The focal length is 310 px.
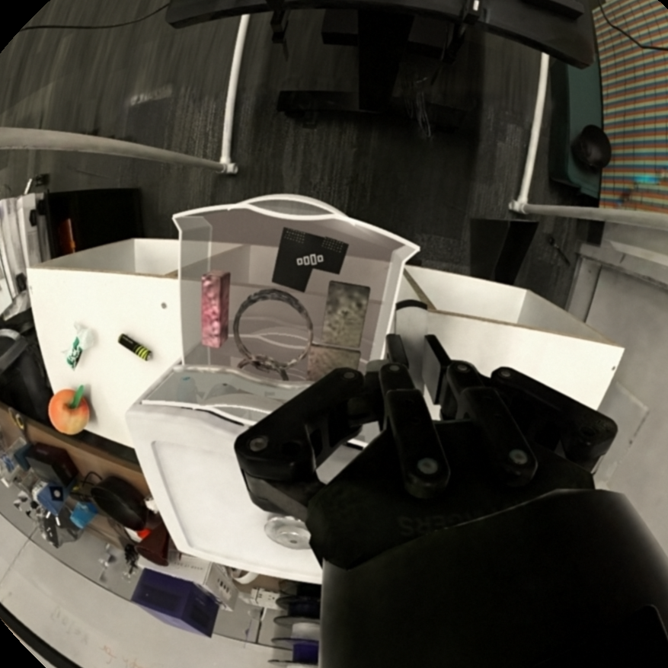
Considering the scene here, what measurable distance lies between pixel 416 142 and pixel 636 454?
1.361 m

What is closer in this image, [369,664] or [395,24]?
[369,664]

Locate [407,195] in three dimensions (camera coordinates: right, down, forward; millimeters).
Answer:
(257, -495, 1014)

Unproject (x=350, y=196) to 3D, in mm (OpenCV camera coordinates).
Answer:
(55, -489, 1034)

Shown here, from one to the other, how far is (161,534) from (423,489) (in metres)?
0.789

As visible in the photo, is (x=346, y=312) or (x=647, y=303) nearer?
(x=346, y=312)

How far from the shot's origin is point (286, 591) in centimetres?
76.0

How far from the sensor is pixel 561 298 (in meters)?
1.095

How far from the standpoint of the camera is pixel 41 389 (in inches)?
35.98

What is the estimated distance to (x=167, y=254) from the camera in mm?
609

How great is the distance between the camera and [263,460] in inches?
3.07

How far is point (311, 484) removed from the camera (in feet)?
0.260

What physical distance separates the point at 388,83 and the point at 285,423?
32.16 inches

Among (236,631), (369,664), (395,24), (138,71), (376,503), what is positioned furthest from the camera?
(138,71)

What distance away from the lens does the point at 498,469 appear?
67 millimetres

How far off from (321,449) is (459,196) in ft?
3.729

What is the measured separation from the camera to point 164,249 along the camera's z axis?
1.983 ft

